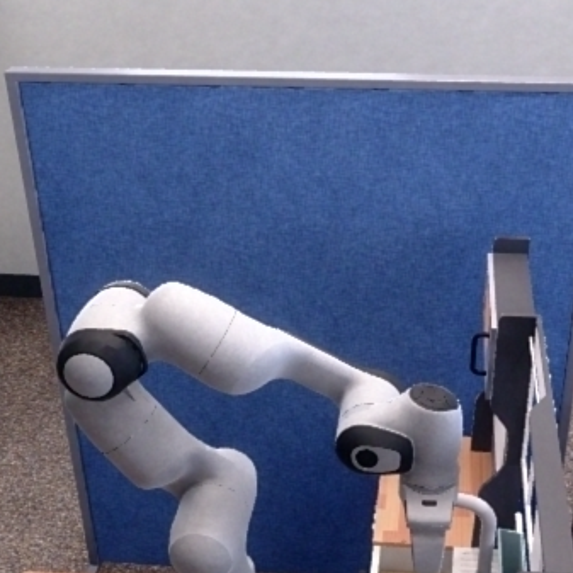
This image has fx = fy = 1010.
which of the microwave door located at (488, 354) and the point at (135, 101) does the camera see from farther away point at (135, 101)
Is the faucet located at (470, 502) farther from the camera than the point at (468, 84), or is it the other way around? point at (468, 84)
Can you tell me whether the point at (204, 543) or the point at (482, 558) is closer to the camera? point at (204, 543)
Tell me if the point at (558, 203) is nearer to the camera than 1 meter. nope
